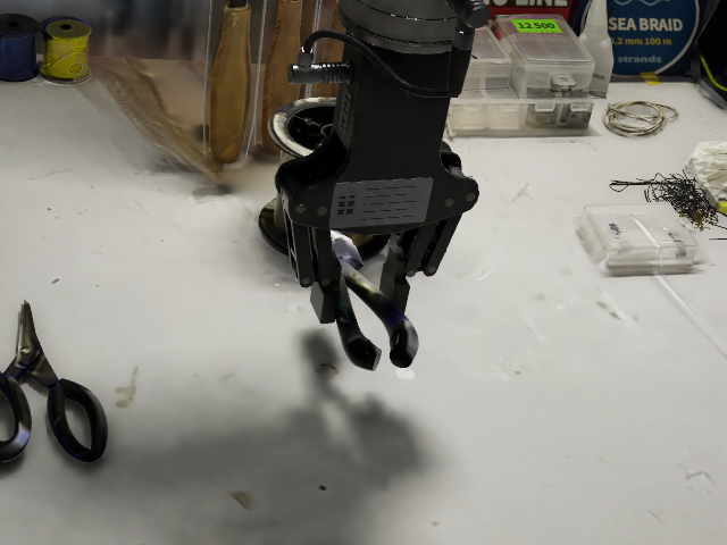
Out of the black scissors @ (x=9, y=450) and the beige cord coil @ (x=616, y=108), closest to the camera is the black scissors.
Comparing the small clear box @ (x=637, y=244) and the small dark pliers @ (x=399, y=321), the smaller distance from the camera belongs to the small dark pliers.
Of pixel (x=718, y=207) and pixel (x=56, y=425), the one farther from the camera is pixel (x=718, y=207).
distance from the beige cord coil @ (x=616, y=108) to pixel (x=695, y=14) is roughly 10.9 cm
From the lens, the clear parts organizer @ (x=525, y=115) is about 89.2 cm away.
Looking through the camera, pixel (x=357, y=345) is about 60.6 cm away.
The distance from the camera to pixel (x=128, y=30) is 92.4 cm.
